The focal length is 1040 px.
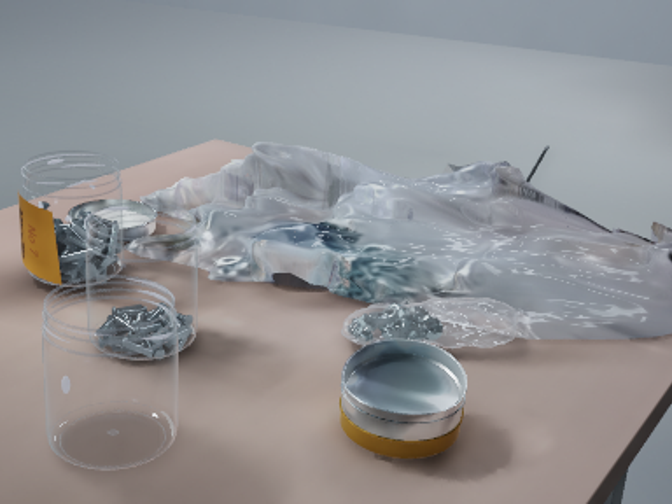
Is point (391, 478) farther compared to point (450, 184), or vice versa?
point (450, 184)

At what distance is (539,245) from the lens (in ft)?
3.102

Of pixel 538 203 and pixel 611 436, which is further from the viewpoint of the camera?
pixel 538 203

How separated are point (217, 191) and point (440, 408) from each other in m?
0.435

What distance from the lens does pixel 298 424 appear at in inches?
27.61

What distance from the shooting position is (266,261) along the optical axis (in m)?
0.902

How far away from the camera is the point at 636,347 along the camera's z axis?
840 millimetres

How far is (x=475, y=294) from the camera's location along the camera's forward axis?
2.900 ft

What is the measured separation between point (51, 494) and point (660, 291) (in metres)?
0.549

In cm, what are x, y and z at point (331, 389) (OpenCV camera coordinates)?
(-0.3, 9.8, 74.7)

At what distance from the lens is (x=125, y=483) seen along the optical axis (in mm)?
627

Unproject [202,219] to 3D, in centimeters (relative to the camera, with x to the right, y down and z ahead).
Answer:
(-12.7, -3.1, 98.8)

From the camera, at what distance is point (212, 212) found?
3.169 feet

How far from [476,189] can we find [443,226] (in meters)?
0.061

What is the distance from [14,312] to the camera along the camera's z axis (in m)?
0.830

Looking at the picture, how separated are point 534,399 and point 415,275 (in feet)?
0.597

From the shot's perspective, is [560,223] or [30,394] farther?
[560,223]

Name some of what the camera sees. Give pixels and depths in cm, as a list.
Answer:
- round metal container (415, 370): 71.5 cm
- crumpled plastic bag (655, 280): 91.5 cm
- clear plastic jar (93, 385): 60.9 cm
